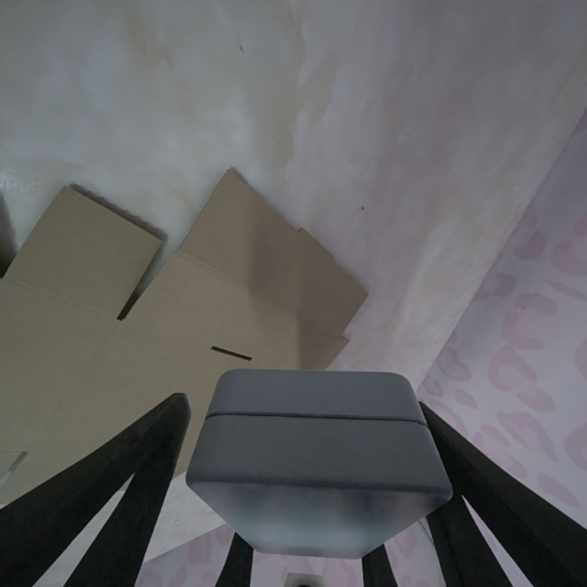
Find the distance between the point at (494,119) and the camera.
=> 153 mm
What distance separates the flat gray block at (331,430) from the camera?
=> 61 mm
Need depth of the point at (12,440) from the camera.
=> 157 mm
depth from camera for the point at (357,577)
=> 486 mm
